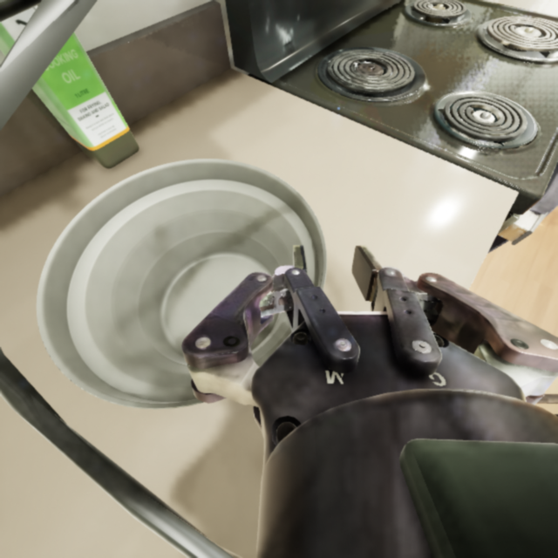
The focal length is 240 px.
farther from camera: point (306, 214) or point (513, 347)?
point (306, 214)

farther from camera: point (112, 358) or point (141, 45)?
point (141, 45)

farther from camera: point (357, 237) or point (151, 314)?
point (357, 237)

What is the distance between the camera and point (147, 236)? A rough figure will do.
25 cm

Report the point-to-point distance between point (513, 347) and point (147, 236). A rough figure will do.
29 cm

